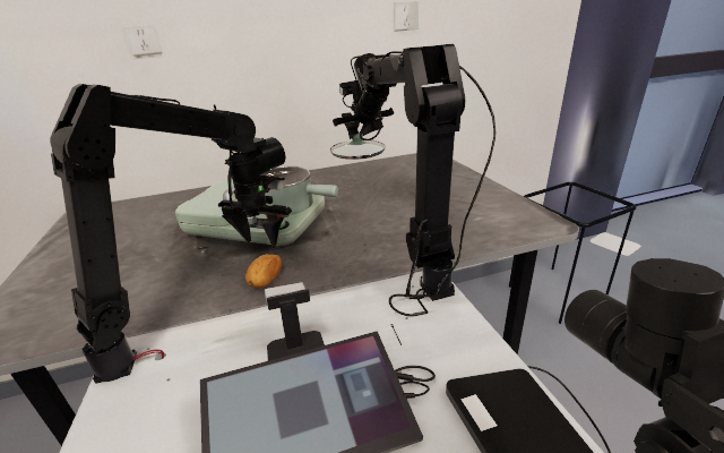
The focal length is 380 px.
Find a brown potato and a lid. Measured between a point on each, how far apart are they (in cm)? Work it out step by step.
Brown potato: pixel (253, 276), depth ≈ 83.2 cm
Lid: pixel (341, 150), depth ≈ 104.8 cm
Difference in the image plane ≈ 36.3 cm
Depth difference = 104.8 - 83.2 = 21.6 cm
Distance = sqrt(difference in the image plane^2 + depth difference^2) = sqrt(36.3^2 + 21.6^2) = 42.2 cm
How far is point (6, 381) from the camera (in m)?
1.523
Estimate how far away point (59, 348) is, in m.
0.726
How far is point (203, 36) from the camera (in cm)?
122.0
